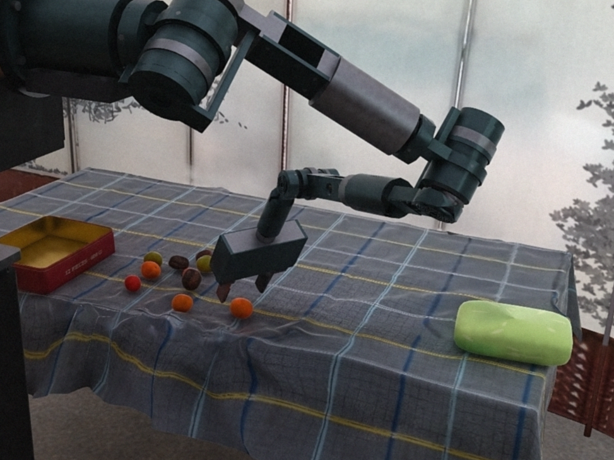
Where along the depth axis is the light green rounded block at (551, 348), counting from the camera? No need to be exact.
1.3 m.
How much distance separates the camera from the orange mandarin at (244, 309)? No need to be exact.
1.4 m.
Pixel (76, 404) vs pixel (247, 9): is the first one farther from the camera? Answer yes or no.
Yes.
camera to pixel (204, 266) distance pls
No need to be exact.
1.6 m.
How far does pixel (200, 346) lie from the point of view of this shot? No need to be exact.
1.4 m.
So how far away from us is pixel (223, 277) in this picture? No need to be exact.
1.3 m.
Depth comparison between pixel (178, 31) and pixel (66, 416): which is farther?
Pixel (66, 416).
